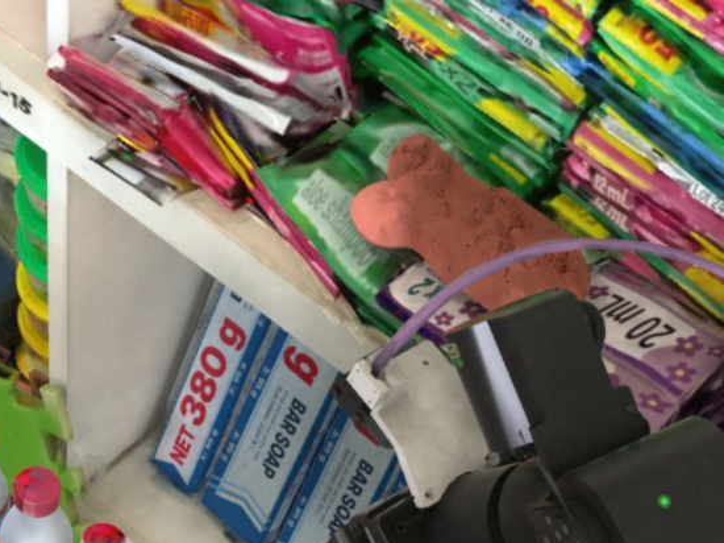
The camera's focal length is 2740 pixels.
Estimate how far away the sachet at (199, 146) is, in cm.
175.1
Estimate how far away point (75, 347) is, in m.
2.038
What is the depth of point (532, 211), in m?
1.670
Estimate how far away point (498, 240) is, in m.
1.644
